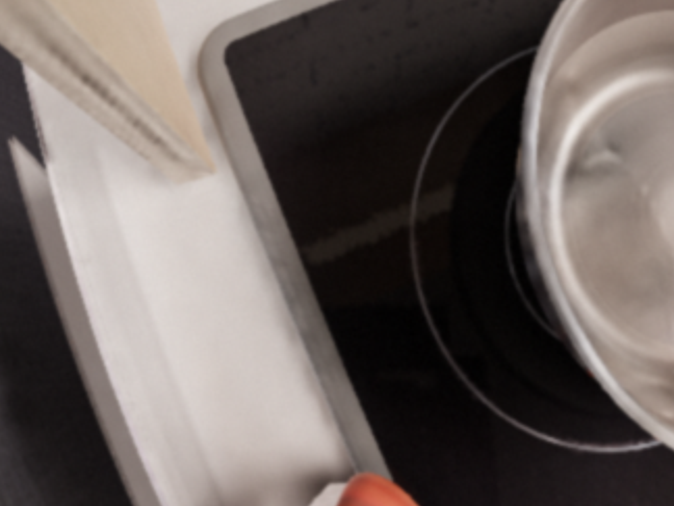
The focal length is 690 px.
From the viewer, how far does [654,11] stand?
154mm

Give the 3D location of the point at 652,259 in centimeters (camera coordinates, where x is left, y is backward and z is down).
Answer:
(-8.0, -16.2, 0.2)

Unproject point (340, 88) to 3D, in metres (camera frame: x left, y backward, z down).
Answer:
(-0.001, -0.170, -0.041)

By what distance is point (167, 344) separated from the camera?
16.9 cm

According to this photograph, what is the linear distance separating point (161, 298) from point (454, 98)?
0.295 feet

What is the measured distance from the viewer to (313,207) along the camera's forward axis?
0.167 m

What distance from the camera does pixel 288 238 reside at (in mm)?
166

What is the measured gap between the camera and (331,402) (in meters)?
0.162

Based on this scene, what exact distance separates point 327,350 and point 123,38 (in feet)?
0.285

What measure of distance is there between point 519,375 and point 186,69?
0.382 ft

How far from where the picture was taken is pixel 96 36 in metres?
0.091

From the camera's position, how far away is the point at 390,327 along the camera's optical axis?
0.163 metres

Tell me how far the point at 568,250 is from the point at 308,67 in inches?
3.16

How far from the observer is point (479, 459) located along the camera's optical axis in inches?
6.28

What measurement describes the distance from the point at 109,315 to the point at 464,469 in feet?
0.319

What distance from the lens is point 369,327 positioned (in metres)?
0.164

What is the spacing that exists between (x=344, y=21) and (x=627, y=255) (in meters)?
0.094

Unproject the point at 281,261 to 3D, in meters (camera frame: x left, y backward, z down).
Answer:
(0.013, -0.165, 0.002)
